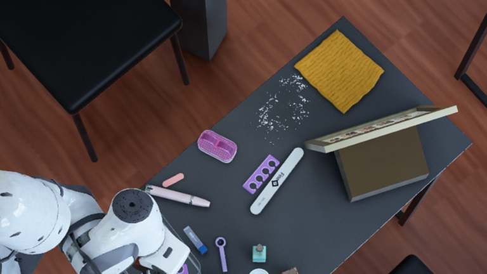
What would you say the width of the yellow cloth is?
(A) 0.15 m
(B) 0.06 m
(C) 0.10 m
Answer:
(A)
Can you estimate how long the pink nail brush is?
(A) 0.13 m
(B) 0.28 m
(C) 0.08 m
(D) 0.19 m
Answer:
(C)
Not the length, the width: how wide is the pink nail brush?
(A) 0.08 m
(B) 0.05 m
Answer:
(B)
